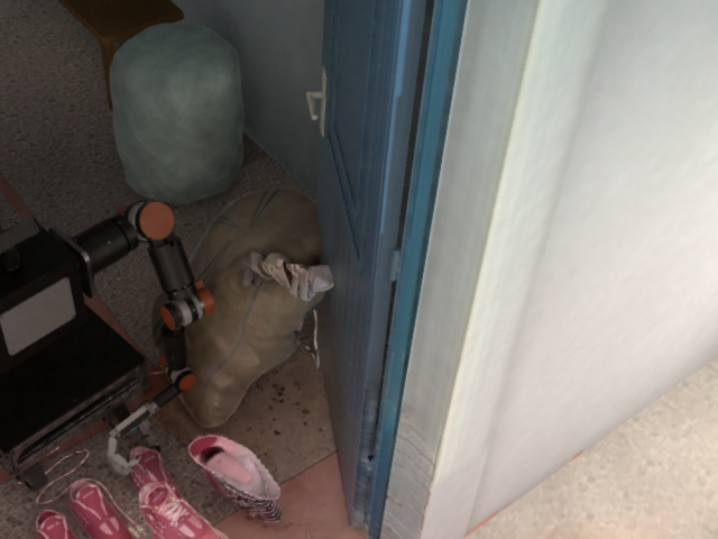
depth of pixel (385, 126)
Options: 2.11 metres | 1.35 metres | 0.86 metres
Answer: 2.11 metres
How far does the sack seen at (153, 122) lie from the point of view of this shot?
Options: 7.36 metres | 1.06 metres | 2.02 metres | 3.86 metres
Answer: 3.86 metres
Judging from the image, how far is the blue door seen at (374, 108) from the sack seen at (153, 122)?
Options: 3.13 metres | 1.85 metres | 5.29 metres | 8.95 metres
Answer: 1.85 metres
